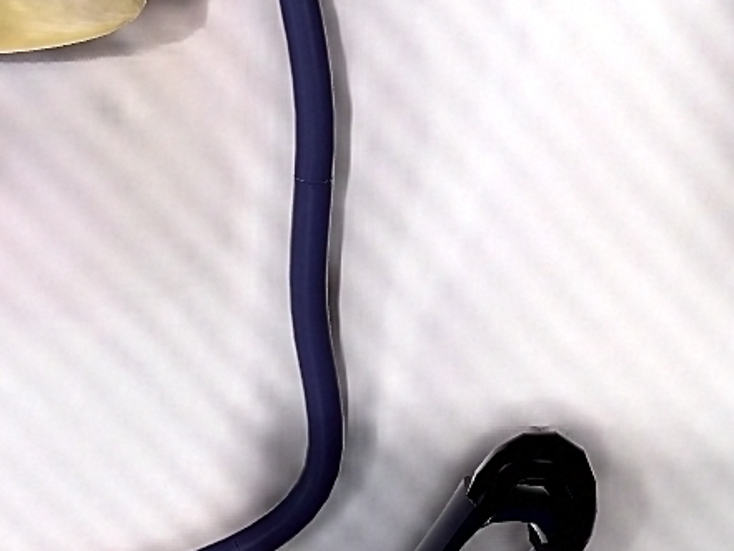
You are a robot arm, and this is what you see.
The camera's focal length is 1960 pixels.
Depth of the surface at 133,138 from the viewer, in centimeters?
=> I'd estimate 28.4 cm.
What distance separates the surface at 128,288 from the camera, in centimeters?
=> I'd say 29.4 cm.
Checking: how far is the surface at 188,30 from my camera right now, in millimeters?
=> Looks like 278 mm.
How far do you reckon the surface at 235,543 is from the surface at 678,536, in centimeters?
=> About 7.1 cm apart.
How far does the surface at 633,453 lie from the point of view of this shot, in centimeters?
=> Roughly 31.4 cm from the viewpoint.
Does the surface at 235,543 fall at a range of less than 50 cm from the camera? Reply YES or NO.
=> YES.
